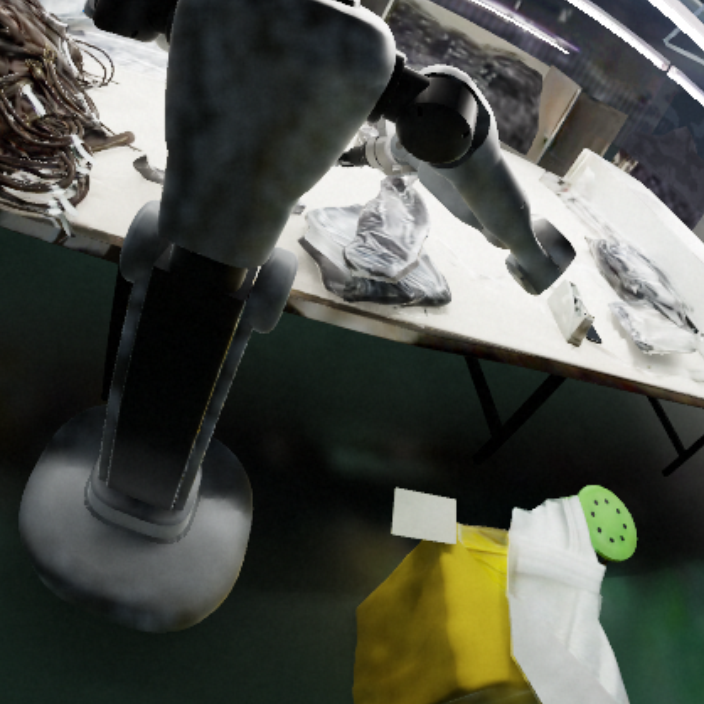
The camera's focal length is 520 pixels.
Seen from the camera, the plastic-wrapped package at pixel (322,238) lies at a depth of 119.1 cm.
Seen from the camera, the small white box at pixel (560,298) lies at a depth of 155.0 cm.
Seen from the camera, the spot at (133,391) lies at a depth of 85.8 cm.
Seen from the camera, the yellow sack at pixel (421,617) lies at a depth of 106.1 cm.
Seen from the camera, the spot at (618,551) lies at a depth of 139.8 cm.
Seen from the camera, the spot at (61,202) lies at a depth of 93.4 cm.
